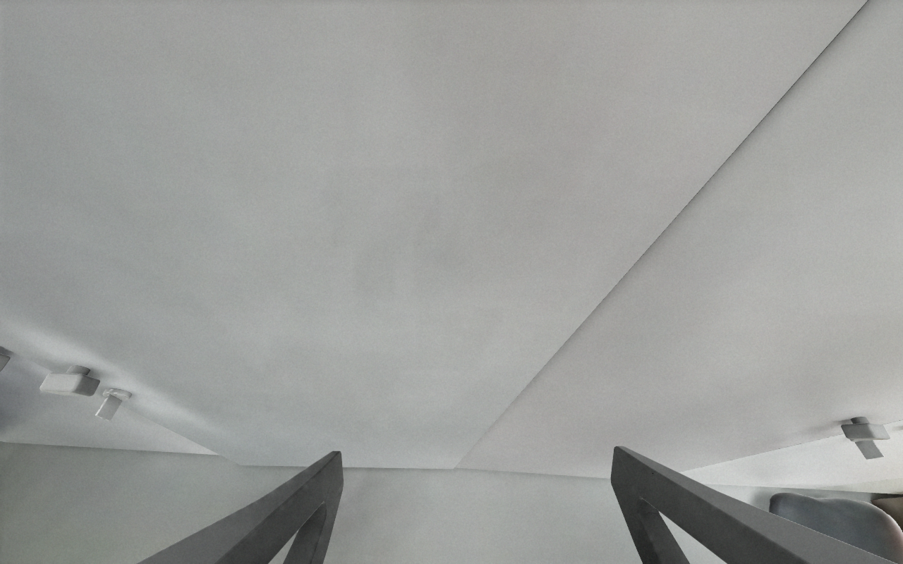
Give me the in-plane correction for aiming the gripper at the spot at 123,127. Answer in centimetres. left by 11.9 cm, up by 11.1 cm
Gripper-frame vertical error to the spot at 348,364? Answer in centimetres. down by 3.6 cm
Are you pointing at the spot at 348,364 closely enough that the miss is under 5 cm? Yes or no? no
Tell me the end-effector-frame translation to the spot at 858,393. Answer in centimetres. right by 35.3 cm, down by 7.4 cm, forward by 17.0 cm
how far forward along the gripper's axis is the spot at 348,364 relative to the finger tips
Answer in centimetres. 14.9 cm
